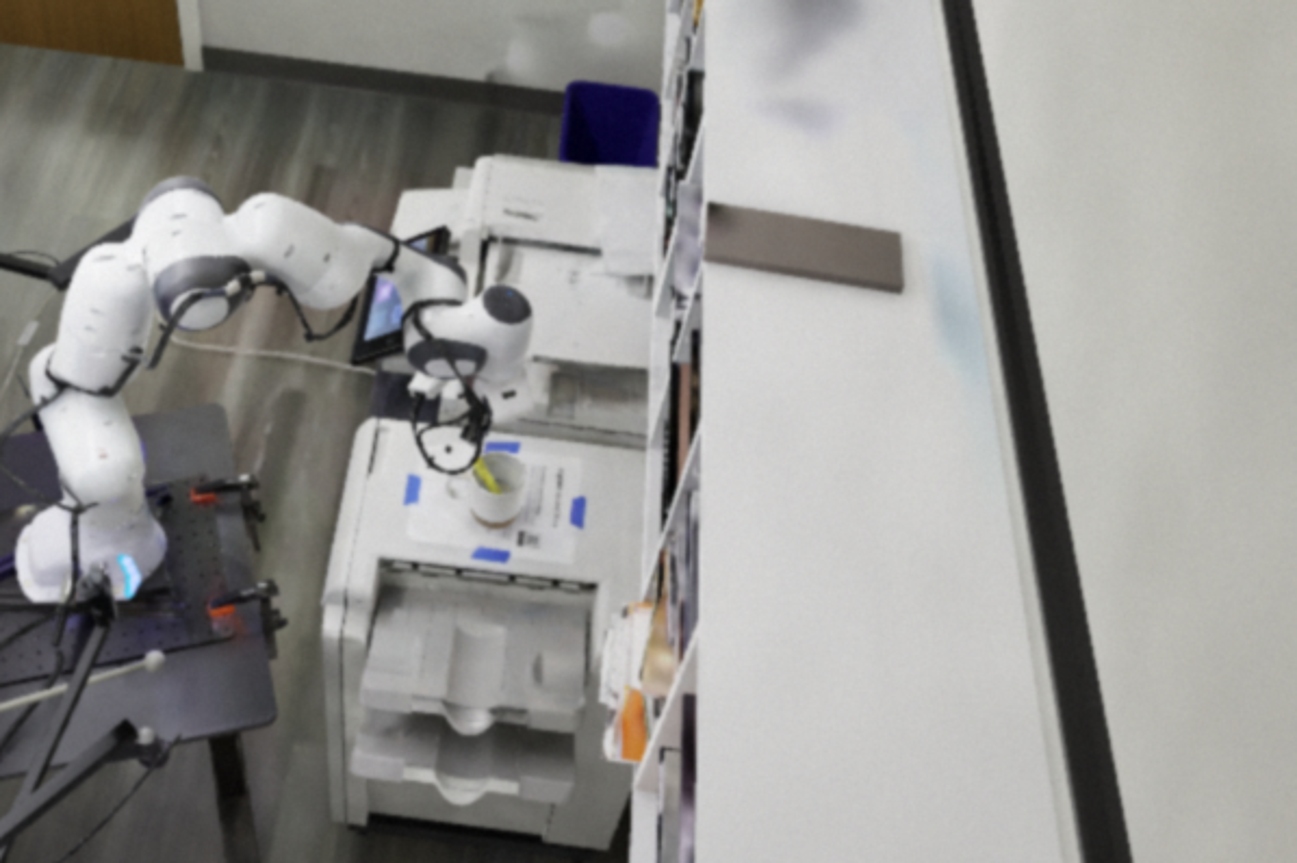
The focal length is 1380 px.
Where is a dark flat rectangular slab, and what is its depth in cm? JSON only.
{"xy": [810, 256], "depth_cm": 159.4}
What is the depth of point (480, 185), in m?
2.599
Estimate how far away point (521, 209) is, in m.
2.564
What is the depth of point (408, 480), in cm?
235.2
